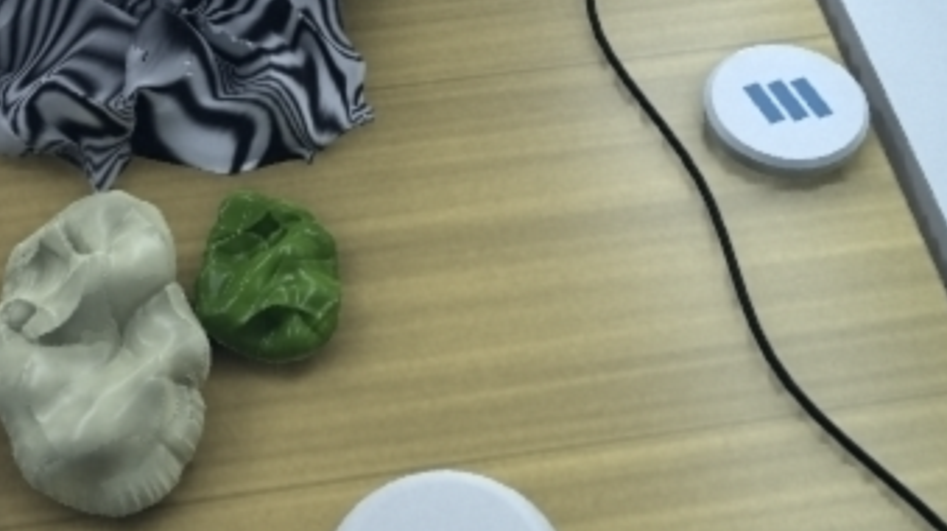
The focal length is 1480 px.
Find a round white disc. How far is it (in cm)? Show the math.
Position in the image: (758, 99)
Endpoints: (704, 111), (868, 111)
Size in the image = 868 - 704 = 164 px
Actual size ≈ 7.3 cm
Depth = focal length × actual size / size in the image = 1480 × 7.3 / 164 = 65.9 cm
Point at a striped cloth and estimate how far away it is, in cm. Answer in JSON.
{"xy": [121, 29], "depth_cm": 65.8}
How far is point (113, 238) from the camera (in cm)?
57.1
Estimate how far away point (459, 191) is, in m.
0.647
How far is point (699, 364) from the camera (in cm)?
59.8
